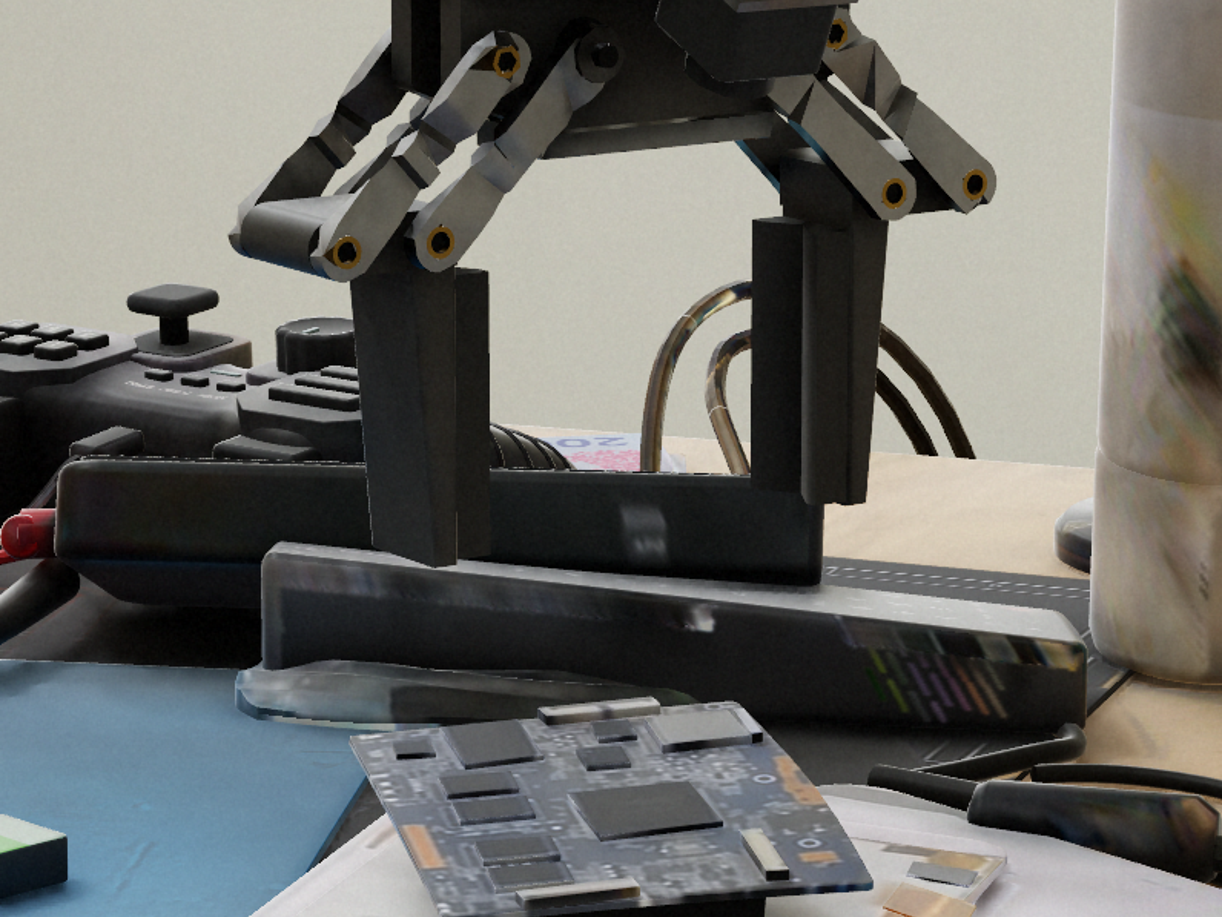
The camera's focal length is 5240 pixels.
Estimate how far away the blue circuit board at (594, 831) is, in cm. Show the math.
Actual size ~ 7.6 cm
Edge pixels: (394, 829), (847, 835)
Size in the image = sqrt((847 - 394)**2 + (835 - 829)**2) = 453 px
Depth = focal length * actual size / size in the image = 5240 * 7.6 / 453 = 87.9 cm
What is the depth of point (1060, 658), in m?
1.089
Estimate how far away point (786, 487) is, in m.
1.030
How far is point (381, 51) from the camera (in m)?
0.968
